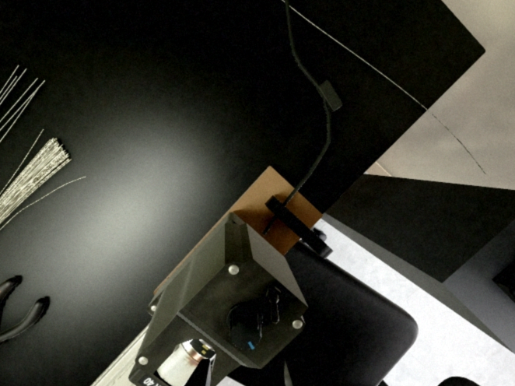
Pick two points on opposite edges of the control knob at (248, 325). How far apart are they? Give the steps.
True span: about 1.8 cm
Edges: (228, 325), (261, 325)
Apparent span = 261 - 228 = 33 px
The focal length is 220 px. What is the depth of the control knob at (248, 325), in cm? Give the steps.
Distance = focal length * true span / apparent span = 220 * 1.8 / 33 = 12.0 cm
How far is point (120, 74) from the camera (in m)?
0.211
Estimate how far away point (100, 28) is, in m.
0.205
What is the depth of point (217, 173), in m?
0.227
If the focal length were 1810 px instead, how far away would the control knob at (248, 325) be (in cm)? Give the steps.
Distance = focal length * true span / apparent span = 1810 * 1.8 / 33 = 98.7 cm
